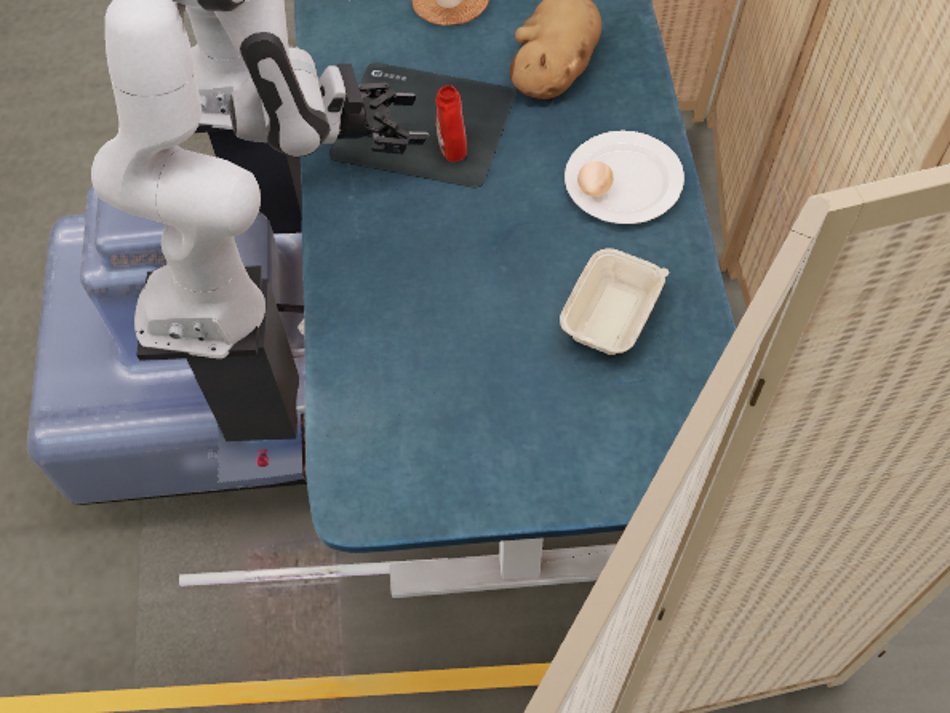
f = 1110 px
Depth to the red ketchup bottle near (x=456, y=139), please. I need it in m. Answer: around 1.96 m
Depth to the beige rectangular food box near (x=608, y=288), please. I need it in m. Answer: around 1.85 m
Depth to the brown capybara plush near (x=555, y=53), please. I need it in m. Answer: around 1.99 m
Depth to the white plate near (x=630, y=162), please. I need it in m. Answer: around 1.98 m
